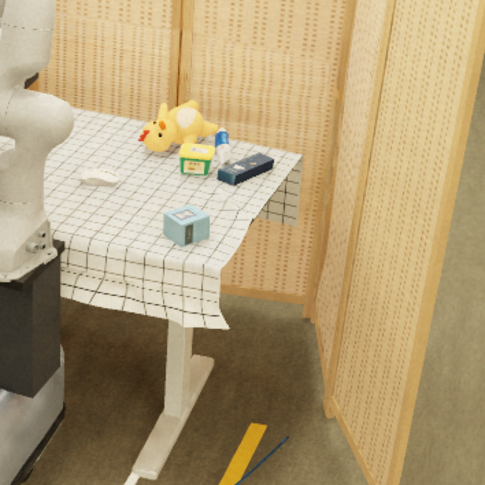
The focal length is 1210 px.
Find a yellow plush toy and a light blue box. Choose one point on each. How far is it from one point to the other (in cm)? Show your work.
Yellow plush toy: pixel (177, 129), depth ≈ 331.4 cm
Light blue box: pixel (178, 224), depth ≈ 283.4 cm
Gap across the image ≈ 22.7 cm
Depth gap = 331.4 − 283.4 = 48.0 cm
Total distance = √(gap across the image² + depth gap²) = √(22.7² + 48.0²) = 53.1 cm
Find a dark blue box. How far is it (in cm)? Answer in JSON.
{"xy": [229, 177], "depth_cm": 316.0}
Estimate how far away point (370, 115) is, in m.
3.123
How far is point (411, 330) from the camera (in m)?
2.890
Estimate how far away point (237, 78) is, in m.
3.678
